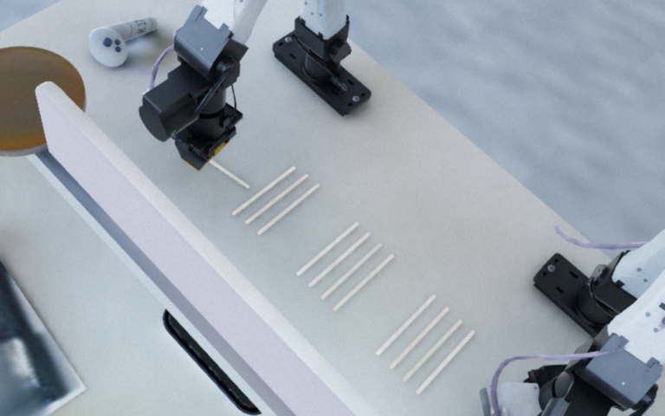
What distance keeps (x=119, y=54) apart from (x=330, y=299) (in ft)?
1.870

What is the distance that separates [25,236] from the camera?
1.036m

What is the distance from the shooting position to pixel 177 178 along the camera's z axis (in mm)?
1123

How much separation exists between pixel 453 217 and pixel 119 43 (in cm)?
65.3

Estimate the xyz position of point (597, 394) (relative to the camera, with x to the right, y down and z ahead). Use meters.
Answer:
(0.314, 0.221, 0.810)

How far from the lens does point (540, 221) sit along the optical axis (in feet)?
3.895

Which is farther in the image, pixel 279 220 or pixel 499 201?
pixel 499 201

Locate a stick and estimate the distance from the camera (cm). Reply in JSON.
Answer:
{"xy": [313, 281], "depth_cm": 106.7}

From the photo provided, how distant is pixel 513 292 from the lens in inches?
43.75

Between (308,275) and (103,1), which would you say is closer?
(308,275)

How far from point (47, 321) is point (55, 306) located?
24 millimetres

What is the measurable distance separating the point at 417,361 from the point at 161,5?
0.811 m

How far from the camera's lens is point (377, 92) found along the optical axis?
50.20 inches

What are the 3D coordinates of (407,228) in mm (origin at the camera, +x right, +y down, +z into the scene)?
(125, 34, 1141)

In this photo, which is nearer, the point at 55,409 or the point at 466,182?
the point at 55,409

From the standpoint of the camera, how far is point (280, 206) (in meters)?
1.126

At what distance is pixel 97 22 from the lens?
1259 millimetres

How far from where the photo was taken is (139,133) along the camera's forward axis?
45.48 inches
